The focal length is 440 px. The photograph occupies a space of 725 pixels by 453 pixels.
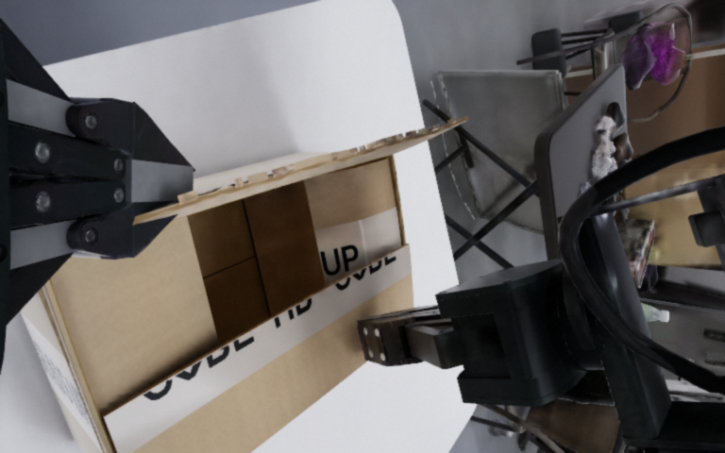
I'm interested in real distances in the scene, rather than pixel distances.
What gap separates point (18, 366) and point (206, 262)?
4.74 inches

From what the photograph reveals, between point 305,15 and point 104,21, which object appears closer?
point 305,15

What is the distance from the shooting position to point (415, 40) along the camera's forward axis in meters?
1.789

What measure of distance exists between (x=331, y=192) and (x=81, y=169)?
0.633 ft

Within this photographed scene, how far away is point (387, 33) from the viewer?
0.448 meters

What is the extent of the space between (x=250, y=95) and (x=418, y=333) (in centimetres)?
22.5

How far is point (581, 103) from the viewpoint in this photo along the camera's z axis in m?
1.142

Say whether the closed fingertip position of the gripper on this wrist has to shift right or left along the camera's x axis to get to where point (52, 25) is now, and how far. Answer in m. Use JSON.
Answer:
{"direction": "left", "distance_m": 0.562}

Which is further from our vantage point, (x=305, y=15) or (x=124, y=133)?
(x=305, y=15)

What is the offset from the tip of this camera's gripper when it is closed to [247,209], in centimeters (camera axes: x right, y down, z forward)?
(-1.4, 0.3, 18.1)

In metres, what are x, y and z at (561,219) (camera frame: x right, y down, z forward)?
(0.083, -0.003, 0.183)

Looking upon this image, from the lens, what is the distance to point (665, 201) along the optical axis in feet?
4.621

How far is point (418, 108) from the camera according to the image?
49.8 centimetres

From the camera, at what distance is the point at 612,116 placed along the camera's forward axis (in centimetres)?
122.7

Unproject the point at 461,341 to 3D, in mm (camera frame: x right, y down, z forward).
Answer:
(46, 53, 203)

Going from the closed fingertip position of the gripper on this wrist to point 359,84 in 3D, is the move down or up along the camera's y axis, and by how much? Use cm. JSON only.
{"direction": "up", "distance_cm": 12.2}

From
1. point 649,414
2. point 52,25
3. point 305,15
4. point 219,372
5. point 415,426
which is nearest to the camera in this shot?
point 649,414

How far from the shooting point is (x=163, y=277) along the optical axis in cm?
21.1

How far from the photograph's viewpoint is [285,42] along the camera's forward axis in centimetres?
35.8

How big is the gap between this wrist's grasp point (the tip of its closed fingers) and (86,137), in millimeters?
51

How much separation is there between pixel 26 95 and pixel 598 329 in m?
0.199

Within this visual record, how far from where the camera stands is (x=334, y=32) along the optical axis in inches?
15.58

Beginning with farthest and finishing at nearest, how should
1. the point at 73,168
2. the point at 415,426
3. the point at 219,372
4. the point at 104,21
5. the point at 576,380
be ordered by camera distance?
the point at 104,21, the point at 415,426, the point at 219,372, the point at 576,380, the point at 73,168

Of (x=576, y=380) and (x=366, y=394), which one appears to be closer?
(x=576, y=380)

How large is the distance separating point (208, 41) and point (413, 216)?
28.9 centimetres

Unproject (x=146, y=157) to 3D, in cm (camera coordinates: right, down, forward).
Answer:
(-6.4, -2.1, 12.9)

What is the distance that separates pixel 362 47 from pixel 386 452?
0.449 meters
